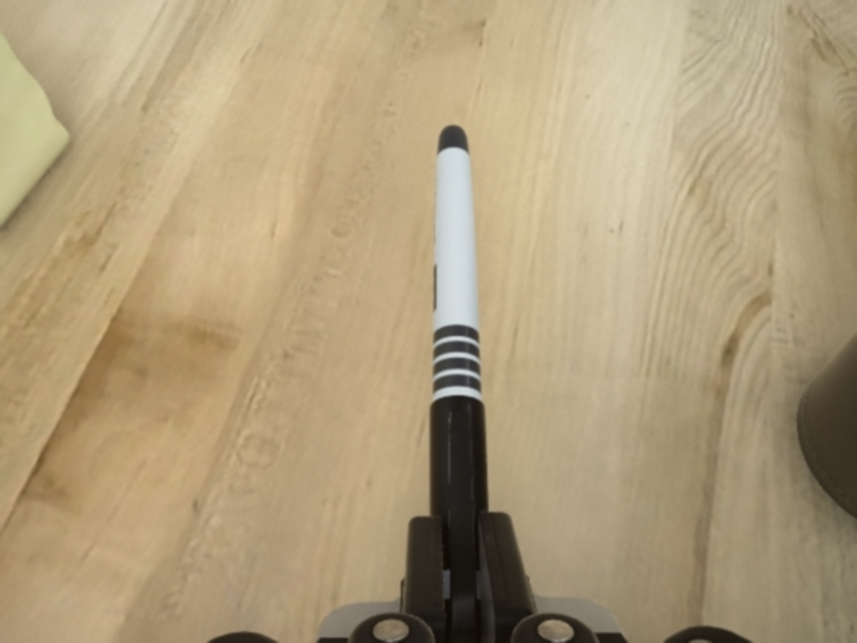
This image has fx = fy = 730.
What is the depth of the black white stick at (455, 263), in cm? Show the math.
Physical span ≈ 1.0 cm
Opposite edges: (434, 263), (476, 263)
Span in pixels = 476 - 434 = 42 px
Distance from the camera = focal length * physical span / span in pixels = 730 * 1.0 / 42 = 17.4 cm
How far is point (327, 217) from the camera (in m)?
0.259
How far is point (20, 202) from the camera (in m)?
0.252
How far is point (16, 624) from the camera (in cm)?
19.3
